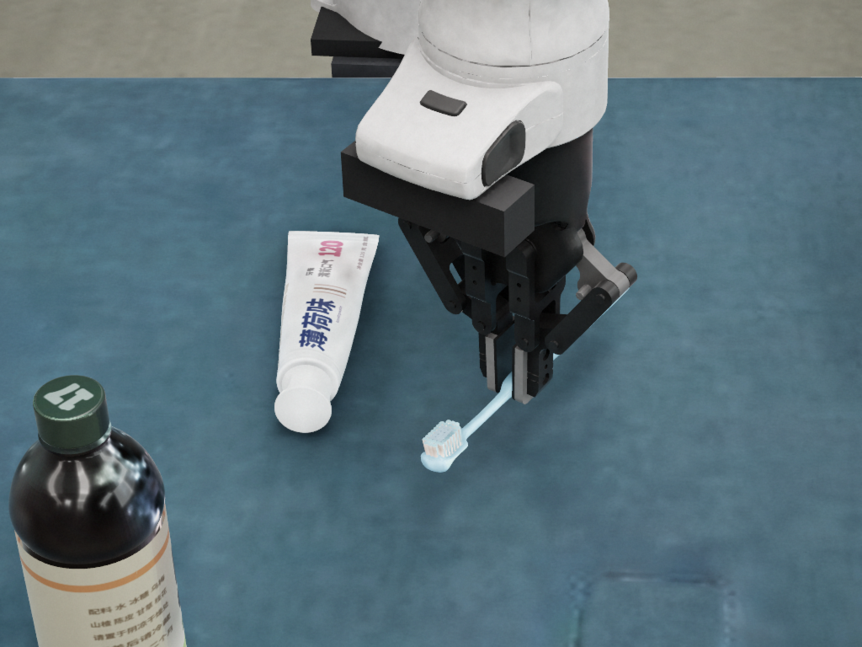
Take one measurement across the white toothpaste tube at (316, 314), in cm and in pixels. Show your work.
Physical size ≈ 4.4 cm
Endpoints: (282, 311), (358, 318)
Apparent size = √((358 - 282)² + (318 - 311)²) = 76 px
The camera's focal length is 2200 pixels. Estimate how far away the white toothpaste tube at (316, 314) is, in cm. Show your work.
Distance from the camera = focal length × physical size / apparent size = 2200 × 4.4 / 76 = 127.4 cm
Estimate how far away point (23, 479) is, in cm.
93.6
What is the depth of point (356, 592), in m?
1.100
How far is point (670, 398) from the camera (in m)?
1.213
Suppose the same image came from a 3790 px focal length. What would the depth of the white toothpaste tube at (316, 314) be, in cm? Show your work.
Distance from the camera = focal length × physical size / apparent size = 3790 × 4.4 / 76 = 219.4 cm
